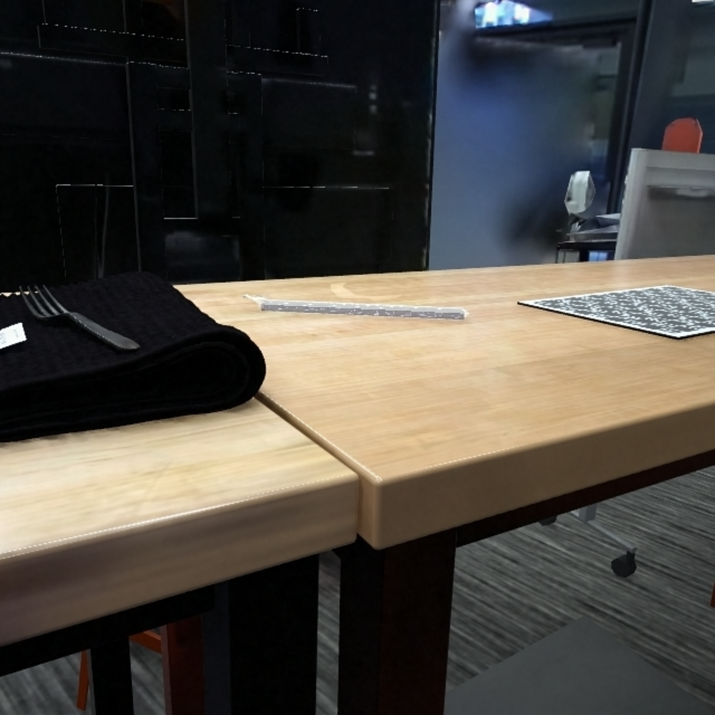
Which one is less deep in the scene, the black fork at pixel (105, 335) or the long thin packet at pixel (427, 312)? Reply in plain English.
It looks like the black fork is nearer.
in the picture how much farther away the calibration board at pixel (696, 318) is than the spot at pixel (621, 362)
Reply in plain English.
Just about 16 centimeters.
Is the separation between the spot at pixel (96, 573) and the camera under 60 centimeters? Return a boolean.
true
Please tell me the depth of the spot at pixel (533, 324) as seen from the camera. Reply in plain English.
66 centimeters, roughly.
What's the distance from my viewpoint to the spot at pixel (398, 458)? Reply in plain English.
Its depth is about 33 centimeters.
